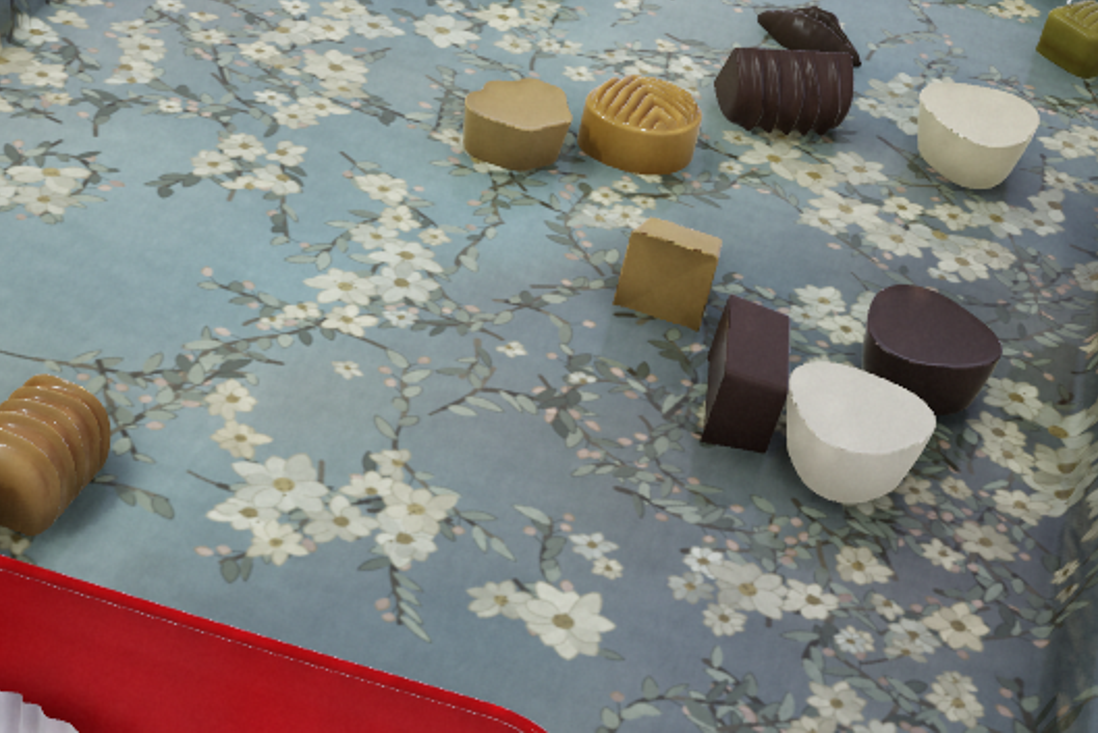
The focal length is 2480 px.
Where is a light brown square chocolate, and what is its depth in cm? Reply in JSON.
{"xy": [652, 266], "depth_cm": 58.2}
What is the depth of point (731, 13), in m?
0.738
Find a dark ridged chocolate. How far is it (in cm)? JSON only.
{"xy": [822, 84], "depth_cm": 67.6}
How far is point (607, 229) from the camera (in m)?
0.614
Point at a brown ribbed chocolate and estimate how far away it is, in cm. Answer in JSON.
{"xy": [65, 422], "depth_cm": 48.1}
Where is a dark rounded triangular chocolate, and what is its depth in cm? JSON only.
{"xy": [939, 370], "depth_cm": 56.7}
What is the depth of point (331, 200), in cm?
59.9
